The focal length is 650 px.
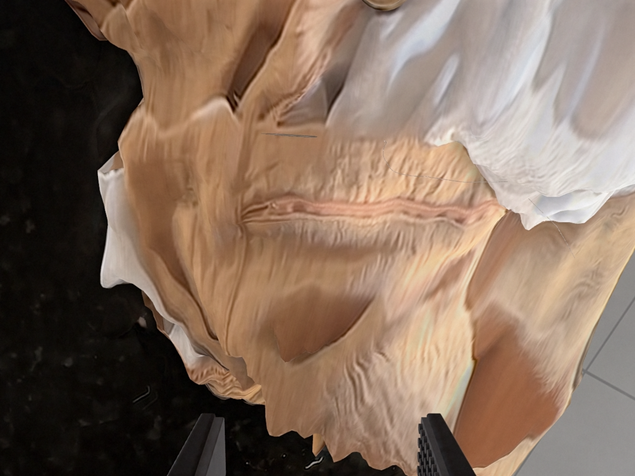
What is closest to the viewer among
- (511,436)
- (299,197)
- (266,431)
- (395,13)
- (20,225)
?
(395,13)

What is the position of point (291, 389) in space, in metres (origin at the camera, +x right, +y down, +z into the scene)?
(-0.010, 0.058, 0.249)

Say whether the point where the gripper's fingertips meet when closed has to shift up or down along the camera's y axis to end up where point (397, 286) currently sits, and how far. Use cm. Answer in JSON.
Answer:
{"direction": "up", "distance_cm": 4.6}

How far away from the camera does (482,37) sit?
0.222m

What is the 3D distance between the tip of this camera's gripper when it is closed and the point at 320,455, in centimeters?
11.2

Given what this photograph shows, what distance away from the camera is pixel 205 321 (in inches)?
10.48

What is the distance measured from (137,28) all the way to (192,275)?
9.8 centimetres

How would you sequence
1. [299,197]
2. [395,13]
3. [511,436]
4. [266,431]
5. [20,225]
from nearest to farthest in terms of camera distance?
[395,13]
[299,197]
[511,436]
[20,225]
[266,431]

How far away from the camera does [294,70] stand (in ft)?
0.728

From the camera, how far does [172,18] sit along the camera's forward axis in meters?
0.232

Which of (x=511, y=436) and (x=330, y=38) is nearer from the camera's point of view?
(x=330, y=38)

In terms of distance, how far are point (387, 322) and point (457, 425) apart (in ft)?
0.183

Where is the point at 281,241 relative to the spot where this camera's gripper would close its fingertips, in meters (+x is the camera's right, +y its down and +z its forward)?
(-0.015, -0.064, 0.041)

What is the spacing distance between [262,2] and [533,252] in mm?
154

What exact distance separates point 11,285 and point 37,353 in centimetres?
3.4

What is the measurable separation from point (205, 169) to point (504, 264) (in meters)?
0.132

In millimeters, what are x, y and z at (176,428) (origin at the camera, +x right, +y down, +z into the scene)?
(-68, 92, 315)

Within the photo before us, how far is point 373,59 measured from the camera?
22.4 cm

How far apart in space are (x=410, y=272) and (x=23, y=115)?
0.181 meters

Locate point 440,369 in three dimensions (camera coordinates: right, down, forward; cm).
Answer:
(4.9, 5.3, 26.1)

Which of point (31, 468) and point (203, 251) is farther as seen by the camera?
point (31, 468)

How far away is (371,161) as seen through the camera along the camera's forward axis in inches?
9.16

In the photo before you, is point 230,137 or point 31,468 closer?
point 230,137

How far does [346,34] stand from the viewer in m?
0.225

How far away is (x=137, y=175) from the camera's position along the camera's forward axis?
0.262 meters

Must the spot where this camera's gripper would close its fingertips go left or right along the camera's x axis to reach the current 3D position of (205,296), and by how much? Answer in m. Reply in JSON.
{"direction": "left", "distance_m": 0.045}

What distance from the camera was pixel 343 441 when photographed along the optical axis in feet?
0.811
